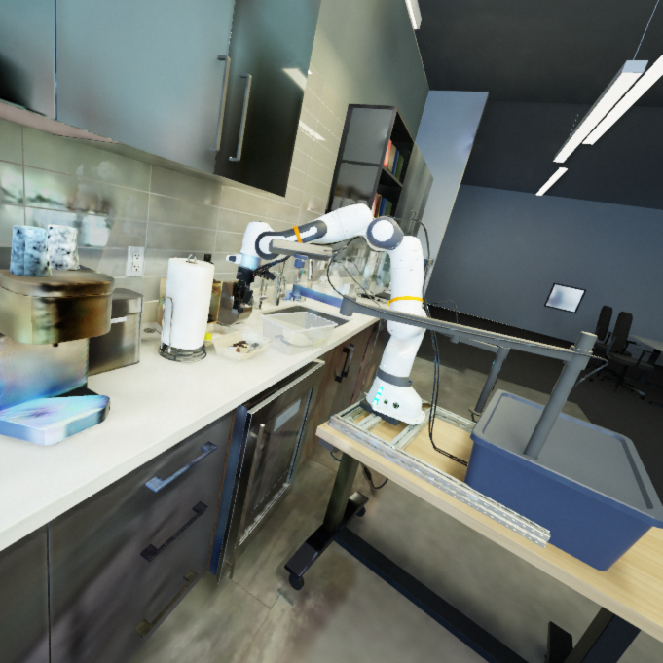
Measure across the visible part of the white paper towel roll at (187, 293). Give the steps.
Physical span ≈ 30.0 cm
Edge pixels: (181, 348), (192, 259)
Apparent span = √((192 − 181)² + (348 − 259)²) = 90 px
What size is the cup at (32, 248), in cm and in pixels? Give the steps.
Physical span ≈ 8.9 cm
Edge pixels: (30, 277), (34, 226)
Apparent span = √((34 − 30)² + (277 − 226)²) = 51 px
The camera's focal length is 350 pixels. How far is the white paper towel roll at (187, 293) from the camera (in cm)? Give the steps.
Distance from the camera = focal length × physical span / apparent span = 350 × 30.0 / 90 = 116.7 cm
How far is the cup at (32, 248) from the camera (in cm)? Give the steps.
Distance from the camera = focal length × physical span / apparent span = 350 × 8.9 / 51 = 61.1 cm
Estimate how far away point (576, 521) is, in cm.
83.7
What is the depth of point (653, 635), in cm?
73.3
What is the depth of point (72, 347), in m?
0.796
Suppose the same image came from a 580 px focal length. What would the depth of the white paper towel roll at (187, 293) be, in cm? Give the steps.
Distance from the camera = focal length × physical span / apparent span = 580 × 30.0 / 90 = 193.3 cm
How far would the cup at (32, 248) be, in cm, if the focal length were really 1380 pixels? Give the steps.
Distance from the camera = focal length × physical span / apparent span = 1380 × 8.9 / 51 = 240.8 cm
